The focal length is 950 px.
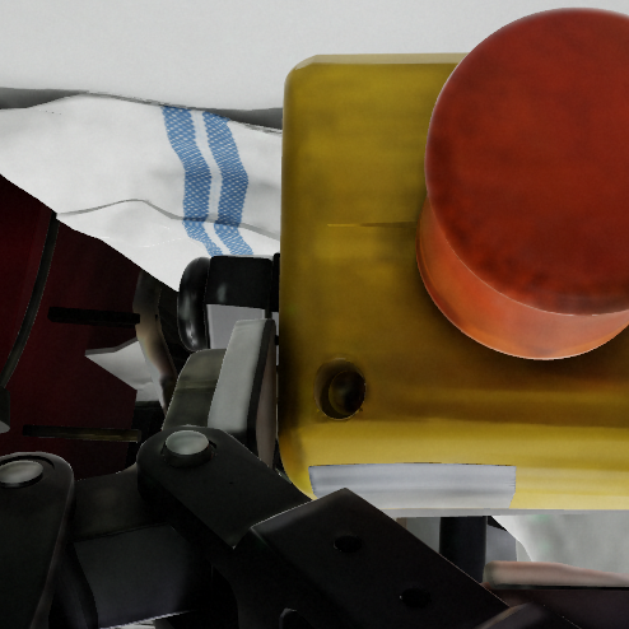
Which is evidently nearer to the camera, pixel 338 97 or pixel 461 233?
pixel 461 233

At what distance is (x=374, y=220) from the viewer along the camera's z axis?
0.148 meters

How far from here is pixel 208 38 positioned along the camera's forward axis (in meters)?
0.305

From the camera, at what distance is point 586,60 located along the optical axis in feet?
0.352

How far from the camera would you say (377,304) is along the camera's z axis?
0.476ft

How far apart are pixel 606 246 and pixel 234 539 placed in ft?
0.165

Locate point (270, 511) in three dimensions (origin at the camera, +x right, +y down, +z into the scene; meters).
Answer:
(-0.005, 0.021, 0.101)

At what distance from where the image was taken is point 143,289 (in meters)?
1.488

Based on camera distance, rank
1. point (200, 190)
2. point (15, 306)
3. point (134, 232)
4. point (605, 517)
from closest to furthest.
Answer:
point (605, 517) → point (200, 190) → point (134, 232) → point (15, 306)

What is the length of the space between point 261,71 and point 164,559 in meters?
0.235

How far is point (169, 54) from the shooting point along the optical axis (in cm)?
31.4

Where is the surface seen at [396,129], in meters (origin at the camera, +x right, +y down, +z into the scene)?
(0.013, -0.030, 0.152)

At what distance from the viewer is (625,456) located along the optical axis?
14.3 cm

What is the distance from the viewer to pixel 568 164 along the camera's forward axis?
0.104 m

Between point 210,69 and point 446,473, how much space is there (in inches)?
8.30

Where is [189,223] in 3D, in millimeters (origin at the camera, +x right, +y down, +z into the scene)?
(-48, -35, 361)

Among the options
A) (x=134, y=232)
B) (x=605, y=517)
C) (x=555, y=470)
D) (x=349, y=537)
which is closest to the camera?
(x=349, y=537)

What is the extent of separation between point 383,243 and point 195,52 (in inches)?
7.39

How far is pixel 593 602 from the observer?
0.092 metres

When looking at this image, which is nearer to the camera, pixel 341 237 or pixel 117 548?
pixel 117 548

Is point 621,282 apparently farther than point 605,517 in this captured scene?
No

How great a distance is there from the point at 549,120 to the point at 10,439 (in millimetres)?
1360

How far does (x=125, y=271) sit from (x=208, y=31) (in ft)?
4.928
